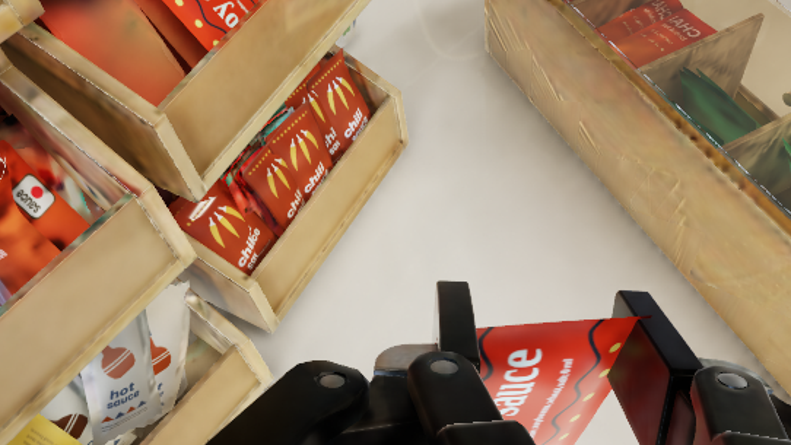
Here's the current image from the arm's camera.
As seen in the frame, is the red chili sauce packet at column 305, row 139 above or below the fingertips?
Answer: above
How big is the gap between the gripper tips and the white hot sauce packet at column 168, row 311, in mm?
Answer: 247
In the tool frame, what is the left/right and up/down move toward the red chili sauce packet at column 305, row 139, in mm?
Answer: left by 91, down by 18
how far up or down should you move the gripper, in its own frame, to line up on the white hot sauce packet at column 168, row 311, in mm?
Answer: down by 84
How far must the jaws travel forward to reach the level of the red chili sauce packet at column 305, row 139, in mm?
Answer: 272
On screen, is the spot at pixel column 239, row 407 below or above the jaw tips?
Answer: below
